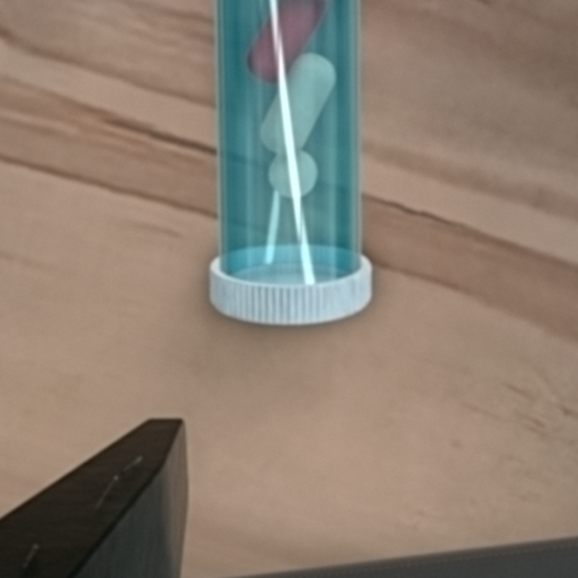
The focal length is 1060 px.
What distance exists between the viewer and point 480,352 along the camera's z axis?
193 mm

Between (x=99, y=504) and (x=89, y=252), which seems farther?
(x=89, y=252)

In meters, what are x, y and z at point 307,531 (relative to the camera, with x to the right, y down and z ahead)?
(0.004, 0.047, 0.206)

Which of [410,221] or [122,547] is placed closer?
[122,547]

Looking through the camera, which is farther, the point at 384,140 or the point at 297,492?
the point at 297,492

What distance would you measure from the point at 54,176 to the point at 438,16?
0.236 feet

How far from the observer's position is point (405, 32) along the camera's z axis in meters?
0.175

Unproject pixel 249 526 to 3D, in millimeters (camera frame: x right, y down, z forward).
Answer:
(-8, 45, 206)

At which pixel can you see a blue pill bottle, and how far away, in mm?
[287,172], 158 mm

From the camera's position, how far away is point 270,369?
7.70 inches

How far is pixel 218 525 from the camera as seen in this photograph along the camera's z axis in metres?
0.207

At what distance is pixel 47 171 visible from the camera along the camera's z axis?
0.185 m

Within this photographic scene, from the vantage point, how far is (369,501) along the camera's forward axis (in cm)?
20.4

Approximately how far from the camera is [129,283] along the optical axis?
0.627 feet

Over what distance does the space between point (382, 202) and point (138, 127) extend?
0.145ft

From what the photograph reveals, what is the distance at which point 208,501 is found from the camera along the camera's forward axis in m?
0.205

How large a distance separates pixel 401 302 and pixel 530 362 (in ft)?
0.087

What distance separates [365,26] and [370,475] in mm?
84
